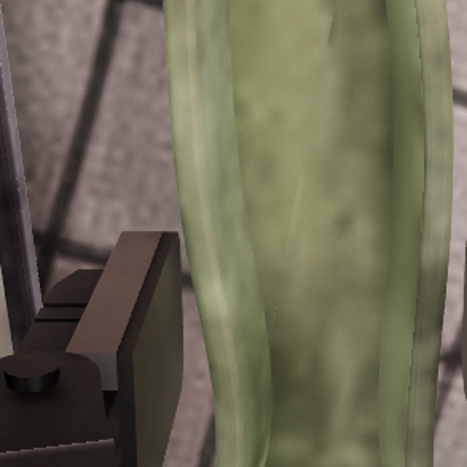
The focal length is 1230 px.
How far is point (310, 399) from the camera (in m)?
0.168
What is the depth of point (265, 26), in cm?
15.4
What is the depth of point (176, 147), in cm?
14.5
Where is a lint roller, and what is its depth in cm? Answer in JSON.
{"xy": [367, 77], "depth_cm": 15.6}
